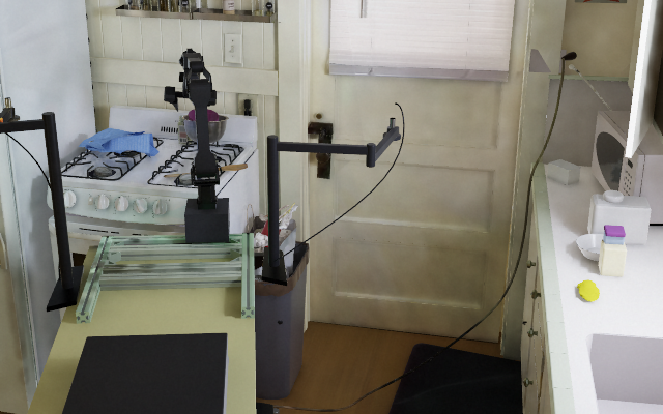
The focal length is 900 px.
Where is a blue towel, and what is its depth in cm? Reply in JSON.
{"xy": [115, 143], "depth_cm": 334.1}
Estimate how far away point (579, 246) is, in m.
2.686
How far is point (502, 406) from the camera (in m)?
3.521
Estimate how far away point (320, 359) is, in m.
3.813
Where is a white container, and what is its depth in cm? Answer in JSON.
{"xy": [632, 223], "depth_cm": 274.7}
